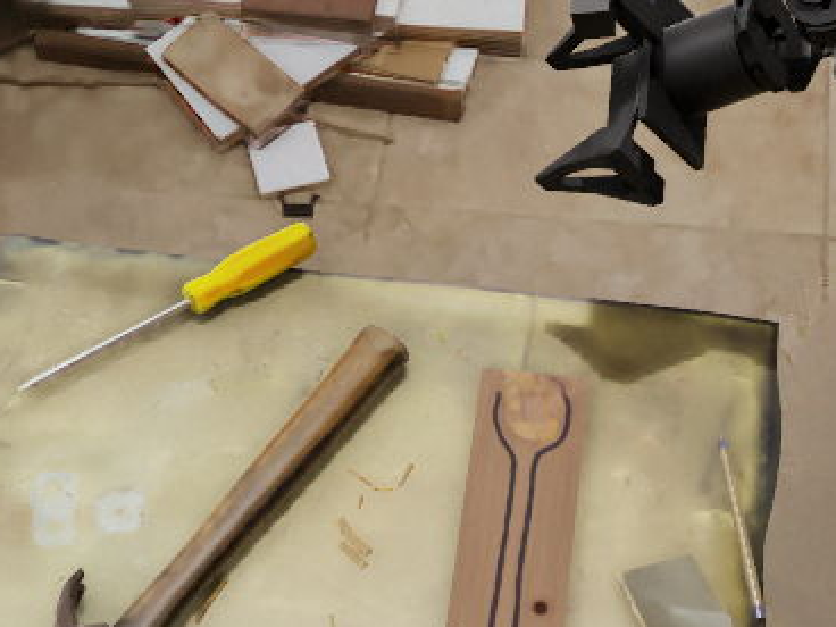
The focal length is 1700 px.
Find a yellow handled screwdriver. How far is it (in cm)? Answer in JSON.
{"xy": [282, 255], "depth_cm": 121.1}
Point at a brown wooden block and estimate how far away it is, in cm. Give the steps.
Position in the image: (489, 616)
Endpoints: (461, 517), (574, 528)
Size in the image = √((574 - 461)² + (528 - 517)²) = 114 px
Real size ≈ 7.2 cm
Depth = focal length × real size / size in the image = 1700 × 7.2 / 114 = 107.4 cm
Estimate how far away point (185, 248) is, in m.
2.16
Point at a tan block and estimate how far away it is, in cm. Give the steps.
Position in the image: (255, 105)
Endpoints: (209, 102), (254, 47)
Size in the image = √((254 - 209)² + (102 - 47)²) = 71 px
Real size ≈ 9.5 cm
Depth = focal length × real size / size in the image = 1700 × 9.5 / 71 = 227.5 cm
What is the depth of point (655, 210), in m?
2.13
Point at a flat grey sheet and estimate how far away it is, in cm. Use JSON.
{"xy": [682, 612], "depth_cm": 105.6}
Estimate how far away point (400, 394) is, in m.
1.17
